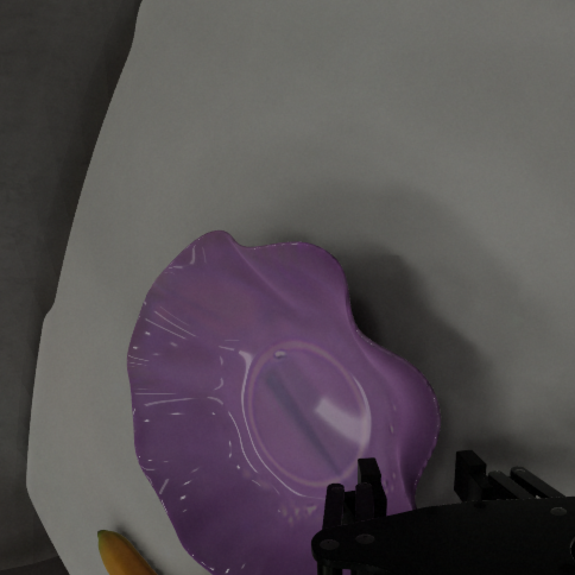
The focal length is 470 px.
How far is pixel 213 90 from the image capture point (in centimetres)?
32.8

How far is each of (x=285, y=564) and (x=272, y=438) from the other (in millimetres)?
82

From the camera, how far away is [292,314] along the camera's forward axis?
0.889ft

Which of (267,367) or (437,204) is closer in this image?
(437,204)

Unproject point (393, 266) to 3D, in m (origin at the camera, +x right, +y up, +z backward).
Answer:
(0.055, 0.011, -0.236)

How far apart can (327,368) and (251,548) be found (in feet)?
0.425

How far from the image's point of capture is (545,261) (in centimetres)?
18.5

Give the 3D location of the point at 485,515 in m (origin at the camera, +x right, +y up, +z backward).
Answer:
(0.058, -0.070, -0.121)

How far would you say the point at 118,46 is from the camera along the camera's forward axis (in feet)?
1.405

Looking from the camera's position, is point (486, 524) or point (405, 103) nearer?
point (486, 524)

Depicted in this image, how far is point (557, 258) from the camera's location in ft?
0.594

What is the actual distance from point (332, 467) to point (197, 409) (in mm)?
103

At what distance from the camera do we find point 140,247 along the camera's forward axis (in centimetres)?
39.3

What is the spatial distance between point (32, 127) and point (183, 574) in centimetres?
46.9

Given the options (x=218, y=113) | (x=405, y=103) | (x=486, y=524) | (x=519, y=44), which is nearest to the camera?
(x=486, y=524)

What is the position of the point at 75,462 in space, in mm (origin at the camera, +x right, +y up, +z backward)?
(-272, -223, -529)

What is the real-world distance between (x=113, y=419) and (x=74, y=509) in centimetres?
23.7

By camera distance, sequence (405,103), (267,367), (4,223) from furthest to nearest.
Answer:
(4,223) > (267,367) > (405,103)

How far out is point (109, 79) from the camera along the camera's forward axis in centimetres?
44.5

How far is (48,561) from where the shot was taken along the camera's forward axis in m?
0.938

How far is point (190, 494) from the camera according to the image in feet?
0.969

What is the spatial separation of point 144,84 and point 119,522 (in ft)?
1.502

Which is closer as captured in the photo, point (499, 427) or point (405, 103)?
point (499, 427)
